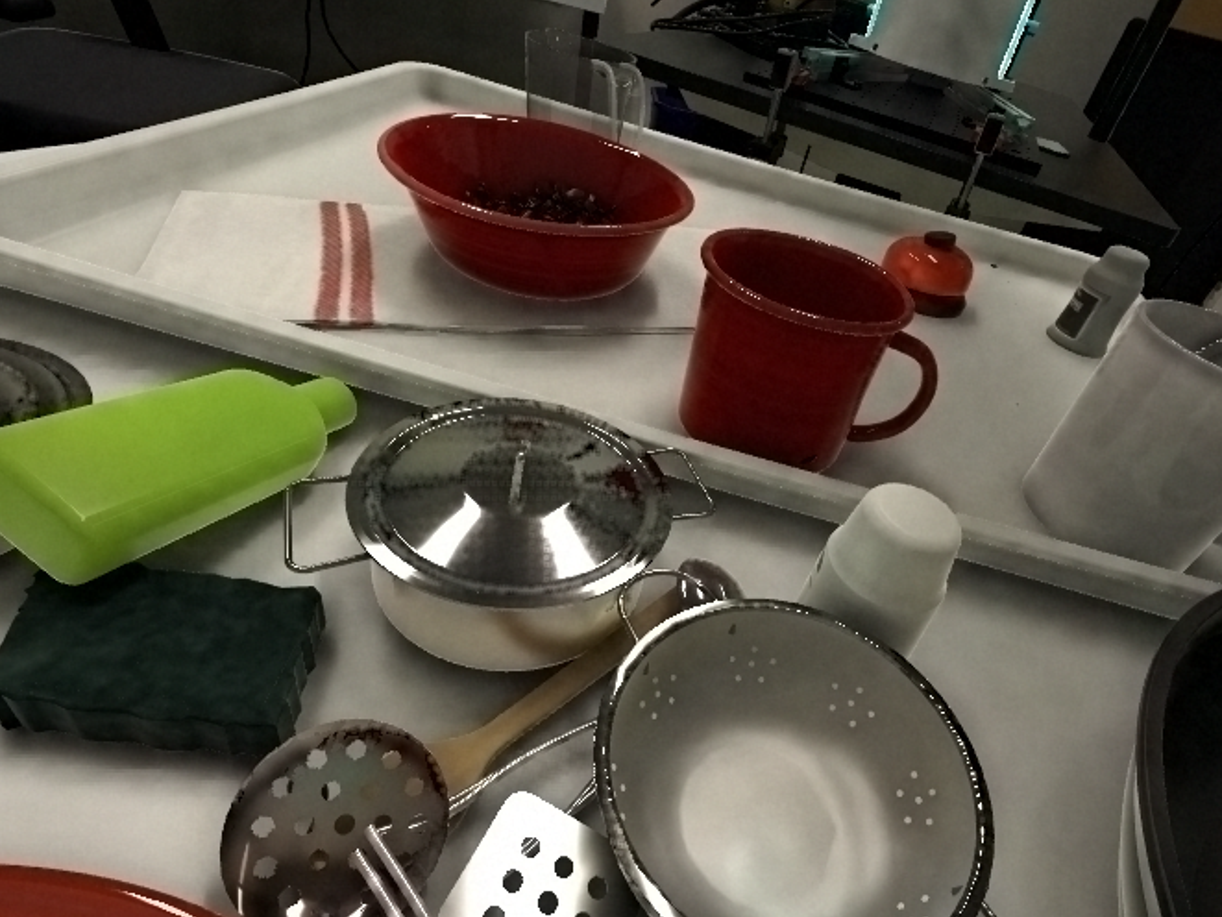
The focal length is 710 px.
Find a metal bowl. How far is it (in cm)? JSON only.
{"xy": [723, 753], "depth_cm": 20.1}
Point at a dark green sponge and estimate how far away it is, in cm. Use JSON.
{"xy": [200, 668], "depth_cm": 17.8}
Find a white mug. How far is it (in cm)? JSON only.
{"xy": [1121, 492], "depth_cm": 29.7}
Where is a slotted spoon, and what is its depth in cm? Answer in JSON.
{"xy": [241, 860], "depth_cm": 15.3}
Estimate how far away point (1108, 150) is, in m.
0.946
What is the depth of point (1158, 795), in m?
0.160
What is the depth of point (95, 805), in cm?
16.4
